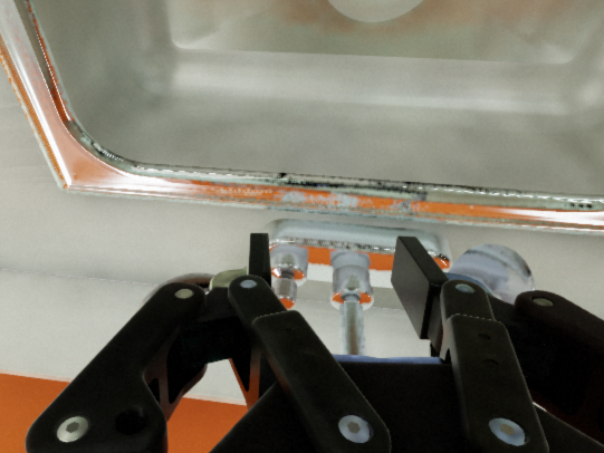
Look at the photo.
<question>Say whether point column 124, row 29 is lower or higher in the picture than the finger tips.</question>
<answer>higher</answer>
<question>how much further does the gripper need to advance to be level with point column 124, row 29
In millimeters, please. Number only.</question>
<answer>222</answer>
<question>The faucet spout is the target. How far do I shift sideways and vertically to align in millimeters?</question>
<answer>right by 37 / down by 105</answer>
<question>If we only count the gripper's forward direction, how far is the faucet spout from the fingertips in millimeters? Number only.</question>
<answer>91</answer>
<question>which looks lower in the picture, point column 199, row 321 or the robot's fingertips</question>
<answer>point column 199, row 321</answer>
